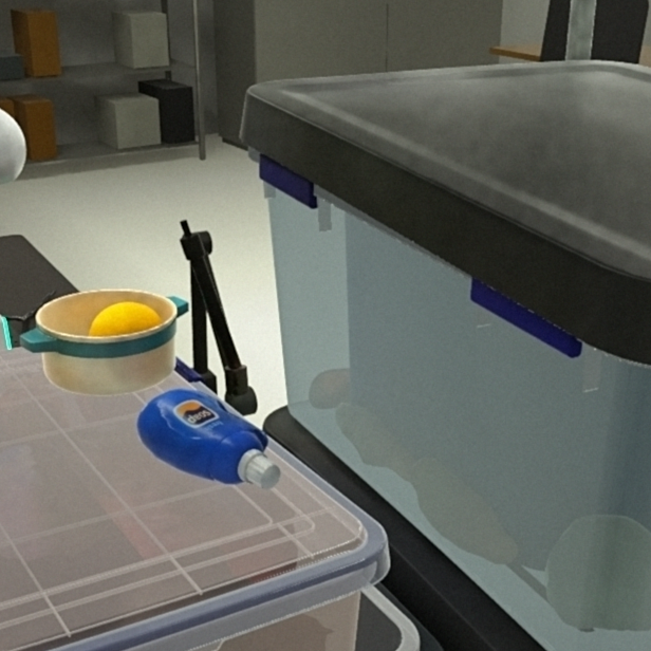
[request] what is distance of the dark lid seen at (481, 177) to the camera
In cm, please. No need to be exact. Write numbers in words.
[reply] Seventy-one centimetres.
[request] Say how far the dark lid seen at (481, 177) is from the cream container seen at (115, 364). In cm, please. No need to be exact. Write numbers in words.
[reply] Thirty-nine centimetres.
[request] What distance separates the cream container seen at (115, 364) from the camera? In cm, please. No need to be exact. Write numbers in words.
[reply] Ninety-five centimetres.
